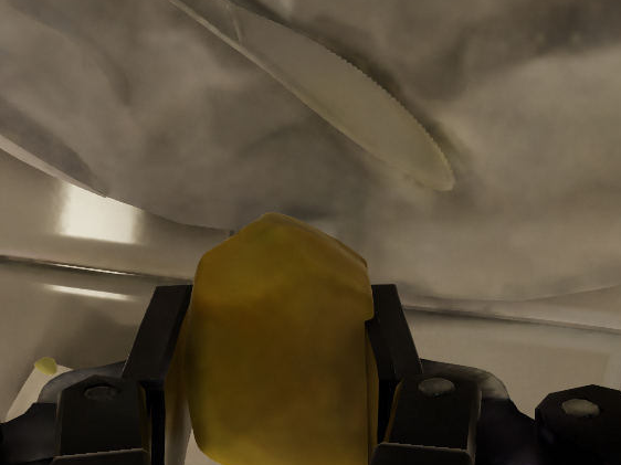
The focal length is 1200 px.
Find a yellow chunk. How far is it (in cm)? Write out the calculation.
Pixel: (254, 371)
Edge pixels: (183, 364), (365, 371)
Size in the image = √((365 − 183)² + (371 − 364)²) = 182 px
True size ≈ 2.8 cm
Depth = focal length × true size / size in the image = 1200 × 2.8 / 182 = 18.5 cm
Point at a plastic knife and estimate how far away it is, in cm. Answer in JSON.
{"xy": [314, 84], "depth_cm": 28.4}
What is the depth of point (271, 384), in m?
0.18
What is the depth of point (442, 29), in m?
0.28
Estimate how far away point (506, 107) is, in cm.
28.5
